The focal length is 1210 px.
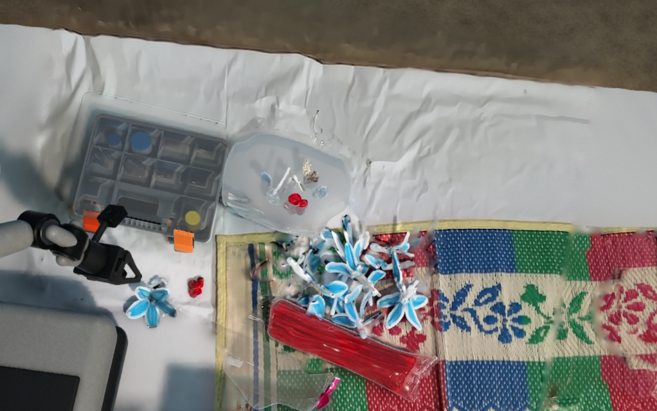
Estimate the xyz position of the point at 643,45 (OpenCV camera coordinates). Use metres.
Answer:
(0.722, -0.365, 2.778)

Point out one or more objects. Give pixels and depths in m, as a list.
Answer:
- blue flower (134,309): 2.416 m
- clear plastic sleeve (281,373): 2.375 m
- grey compartment box (126,156): 2.541 m

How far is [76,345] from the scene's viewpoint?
220.4 cm

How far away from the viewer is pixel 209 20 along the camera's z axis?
2.780 meters

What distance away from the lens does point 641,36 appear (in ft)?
9.156

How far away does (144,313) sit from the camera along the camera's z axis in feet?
7.911

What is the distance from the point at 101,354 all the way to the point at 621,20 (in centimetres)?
142.8

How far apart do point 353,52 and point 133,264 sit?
2.571 feet

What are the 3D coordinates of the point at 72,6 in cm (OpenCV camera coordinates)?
(-58.8, -45.8, 278.9)

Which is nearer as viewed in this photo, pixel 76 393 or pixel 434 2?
pixel 76 393

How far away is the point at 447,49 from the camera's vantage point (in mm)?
2760

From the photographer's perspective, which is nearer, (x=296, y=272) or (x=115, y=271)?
(x=115, y=271)

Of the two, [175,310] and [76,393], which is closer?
[76,393]

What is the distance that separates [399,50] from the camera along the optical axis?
275.5 cm

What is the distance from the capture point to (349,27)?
278.1 cm

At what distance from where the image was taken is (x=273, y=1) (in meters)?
2.809

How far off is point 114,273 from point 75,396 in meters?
0.232

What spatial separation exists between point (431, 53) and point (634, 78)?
1.512 ft
